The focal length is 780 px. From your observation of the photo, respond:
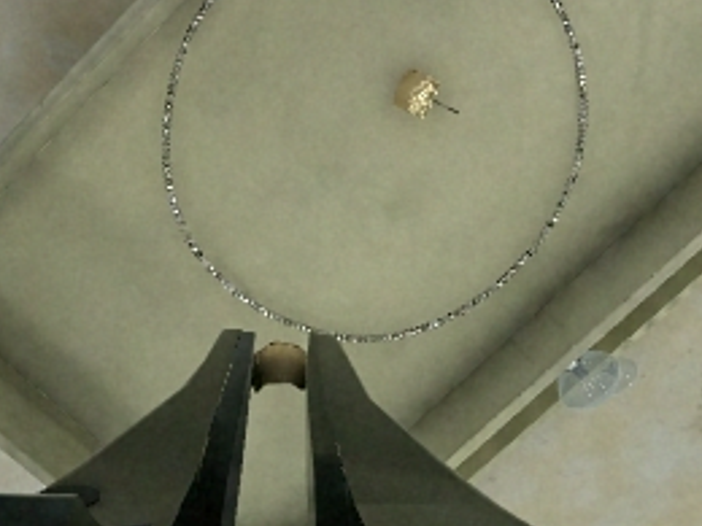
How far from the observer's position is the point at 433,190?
20.8 cm

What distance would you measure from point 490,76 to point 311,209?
0.057 meters

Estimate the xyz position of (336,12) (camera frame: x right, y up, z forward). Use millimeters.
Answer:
(-4, 63, 194)

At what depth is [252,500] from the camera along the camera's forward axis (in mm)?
228

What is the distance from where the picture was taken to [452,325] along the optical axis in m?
0.218

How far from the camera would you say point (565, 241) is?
21.4 cm

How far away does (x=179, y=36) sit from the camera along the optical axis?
19.3 cm

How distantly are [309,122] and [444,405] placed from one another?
0.086 metres

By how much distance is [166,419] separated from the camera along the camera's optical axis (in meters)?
0.096

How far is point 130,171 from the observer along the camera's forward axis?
201 mm

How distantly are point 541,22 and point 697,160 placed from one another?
0.057m

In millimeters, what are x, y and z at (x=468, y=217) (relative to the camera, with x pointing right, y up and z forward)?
(31, 13, 211)

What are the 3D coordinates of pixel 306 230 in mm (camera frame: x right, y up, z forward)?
(-12, 9, 208)

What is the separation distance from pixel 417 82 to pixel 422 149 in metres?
0.019

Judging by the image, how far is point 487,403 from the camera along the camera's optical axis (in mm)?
205

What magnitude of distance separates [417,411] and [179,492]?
0.154m

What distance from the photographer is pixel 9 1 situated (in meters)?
0.288
